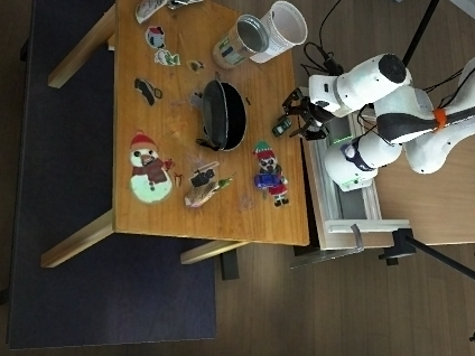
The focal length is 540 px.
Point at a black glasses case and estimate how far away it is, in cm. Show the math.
Position in the image: (224, 128)
Endpoints: (201, 113), (247, 119)
Apparent span = √((247 − 201)² + (119 − 113)²) = 46 px
Real span ≈ 10.5 cm
Distance from the camera = focal length × real span ÷ apparent span = 540 × 10.5 ÷ 46 = 123.3 cm
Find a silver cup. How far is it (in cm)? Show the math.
Position in the image: (255, 36)
Endpoints: (220, 65), (262, 23)
Apparent span = √((262 − 220)² + (65 − 23)²) = 59 px
Real span ≈ 14.3 cm
Distance from the camera = focal length × real span ÷ apparent span = 540 × 14.3 ÷ 59 = 130.9 cm
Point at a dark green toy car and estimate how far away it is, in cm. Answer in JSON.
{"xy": [278, 132], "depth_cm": 137.2}
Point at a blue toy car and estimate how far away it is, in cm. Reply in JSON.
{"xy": [264, 180], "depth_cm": 128.4}
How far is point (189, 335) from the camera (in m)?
1.663
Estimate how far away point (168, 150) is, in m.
1.162
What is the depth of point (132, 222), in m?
1.063
